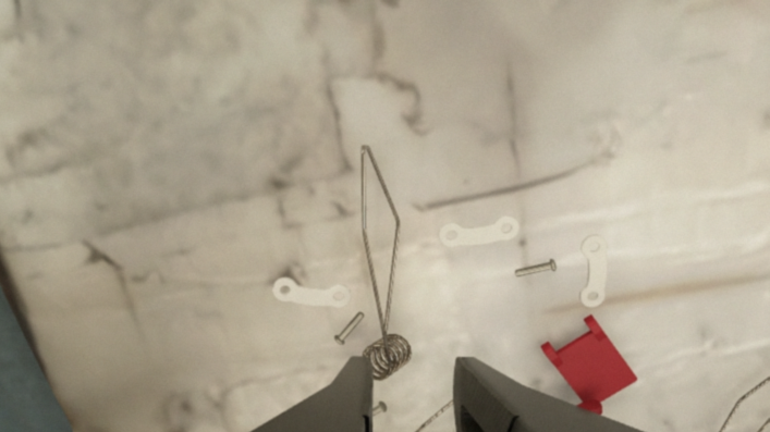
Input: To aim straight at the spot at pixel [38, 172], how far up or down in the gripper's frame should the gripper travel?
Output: up 5.0 centimeters
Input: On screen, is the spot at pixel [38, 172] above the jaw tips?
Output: yep
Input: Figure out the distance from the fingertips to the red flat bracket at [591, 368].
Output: 5.8 centimeters
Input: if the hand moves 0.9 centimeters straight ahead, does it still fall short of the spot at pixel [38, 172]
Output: yep
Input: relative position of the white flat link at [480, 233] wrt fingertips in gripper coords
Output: right 1.9 centimeters, then up 3.3 centimeters, then forward 1.9 centimeters
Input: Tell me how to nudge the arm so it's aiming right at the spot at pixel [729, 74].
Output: right 8.0 centimeters, then up 7.5 centimeters
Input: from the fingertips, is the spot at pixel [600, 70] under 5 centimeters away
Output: nope
